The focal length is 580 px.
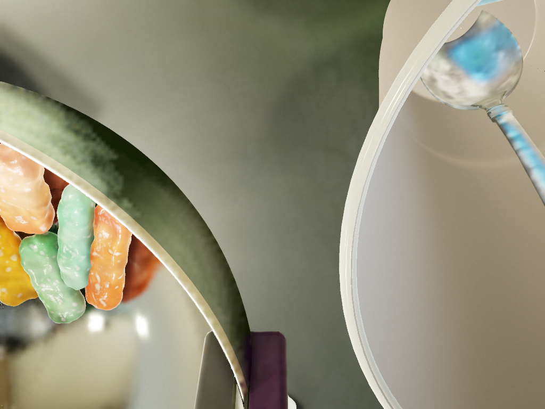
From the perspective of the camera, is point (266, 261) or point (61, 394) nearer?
point (61, 394)

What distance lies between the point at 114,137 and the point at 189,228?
0.021 m

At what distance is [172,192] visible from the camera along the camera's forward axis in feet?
0.328

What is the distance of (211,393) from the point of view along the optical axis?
9.4 centimetres

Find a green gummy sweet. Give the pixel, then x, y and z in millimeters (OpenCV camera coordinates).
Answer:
(46,273), at (-61, 19, 156)

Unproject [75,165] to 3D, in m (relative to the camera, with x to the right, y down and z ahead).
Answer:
(-0.028, -0.006, 0.081)

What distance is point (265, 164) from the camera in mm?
256

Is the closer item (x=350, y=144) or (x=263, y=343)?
(x=263, y=343)

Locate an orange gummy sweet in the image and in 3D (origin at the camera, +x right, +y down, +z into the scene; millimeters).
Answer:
(106, 290), at (-44, 23, 153)

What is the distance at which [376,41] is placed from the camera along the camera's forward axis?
0.750ft

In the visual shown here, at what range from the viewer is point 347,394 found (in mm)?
312

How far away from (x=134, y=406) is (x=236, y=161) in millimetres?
126

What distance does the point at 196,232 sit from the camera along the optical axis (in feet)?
0.319

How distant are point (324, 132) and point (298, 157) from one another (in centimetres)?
1.6

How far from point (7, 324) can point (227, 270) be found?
0.094 meters

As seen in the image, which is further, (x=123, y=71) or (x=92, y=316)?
(x=123, y=71)

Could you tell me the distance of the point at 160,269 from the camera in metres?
0.152

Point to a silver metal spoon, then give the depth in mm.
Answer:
[497, 58], 209 mm

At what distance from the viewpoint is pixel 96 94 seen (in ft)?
0.816

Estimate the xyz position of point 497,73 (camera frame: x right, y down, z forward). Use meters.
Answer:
(0.080, -0.047, 0.206)
